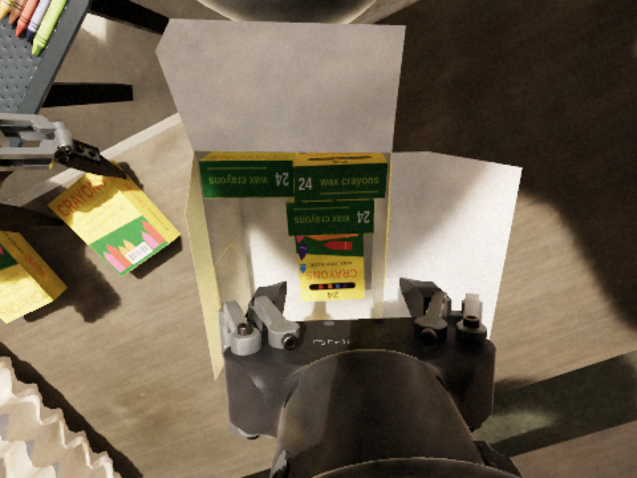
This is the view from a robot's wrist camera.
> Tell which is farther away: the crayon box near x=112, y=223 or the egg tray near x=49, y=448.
The egg tray is further.
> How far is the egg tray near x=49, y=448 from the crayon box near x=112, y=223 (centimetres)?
Roughly 31.9 centimetres in a straight line.
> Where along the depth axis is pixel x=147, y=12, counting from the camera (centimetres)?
Close to 59.8 centimetres.
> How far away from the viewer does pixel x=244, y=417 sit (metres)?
0.115 metres, roughly.
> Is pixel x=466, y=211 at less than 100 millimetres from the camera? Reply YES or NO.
NO
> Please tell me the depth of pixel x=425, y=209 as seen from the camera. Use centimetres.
It's roughly 24.8 centimetres from the lens.
